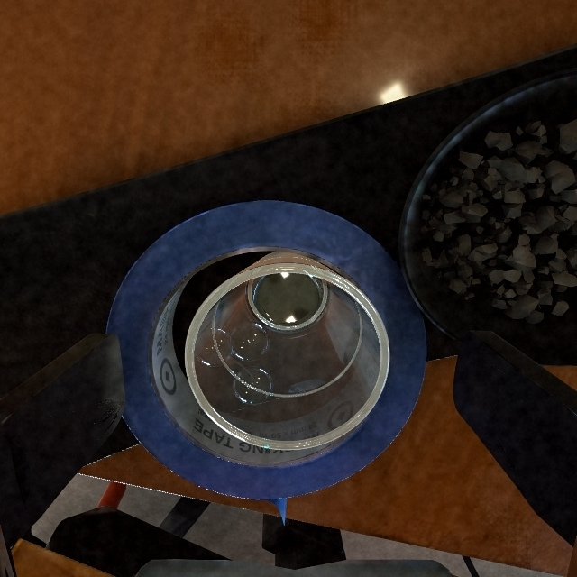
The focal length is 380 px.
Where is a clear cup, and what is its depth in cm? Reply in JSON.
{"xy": [306, 349], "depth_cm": 13.8}
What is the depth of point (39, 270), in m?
0.14
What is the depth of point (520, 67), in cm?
11.9
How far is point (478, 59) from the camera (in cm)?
14.0
